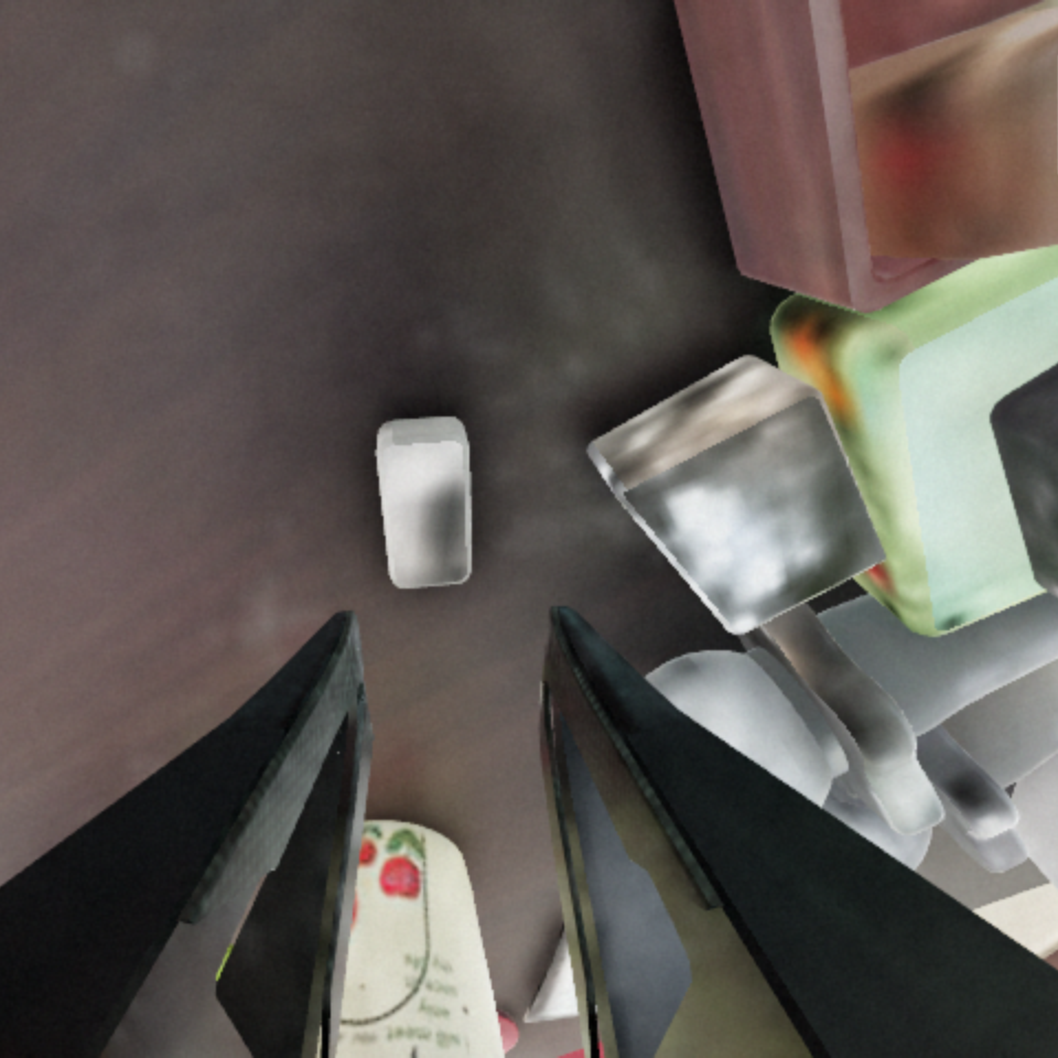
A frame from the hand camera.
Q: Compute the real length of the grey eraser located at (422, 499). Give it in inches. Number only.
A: 1.7
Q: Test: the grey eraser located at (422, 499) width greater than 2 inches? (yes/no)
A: No
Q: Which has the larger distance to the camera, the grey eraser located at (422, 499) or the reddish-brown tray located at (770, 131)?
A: grey eraser
